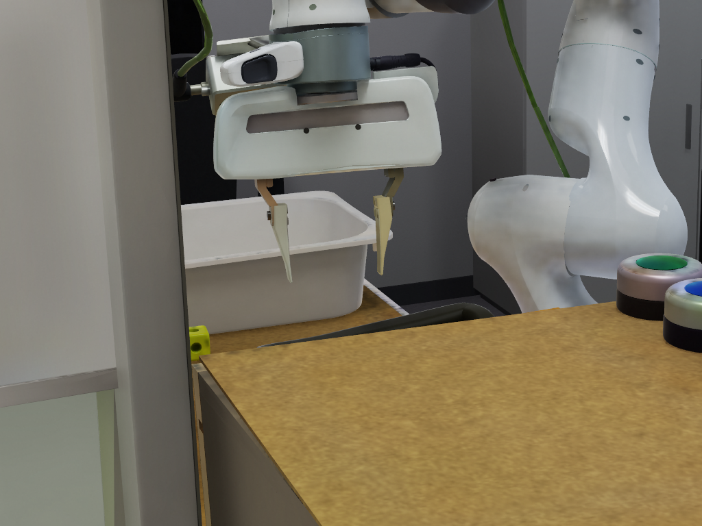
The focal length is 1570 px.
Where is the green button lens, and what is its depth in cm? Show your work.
Position in the image: (657, 264)
Edge pixels: (636, 263), (686, 263)
Apparent span = 686 - 636 = 50 px
Physical span: about 3.9 cm
Distance = focal length * physical span / apparent span = 1570 * 3.9 / 50 = 122.5 cm
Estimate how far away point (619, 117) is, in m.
1.691
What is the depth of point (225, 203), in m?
2.152
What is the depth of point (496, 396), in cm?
107.4
